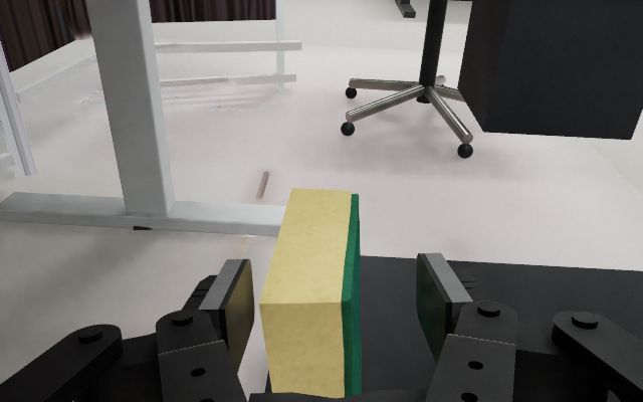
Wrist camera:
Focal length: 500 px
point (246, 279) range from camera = 15cm
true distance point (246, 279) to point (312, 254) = 3cm
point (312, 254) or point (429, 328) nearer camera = point (429, 328)
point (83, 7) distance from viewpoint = 130cm
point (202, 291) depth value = 14cm
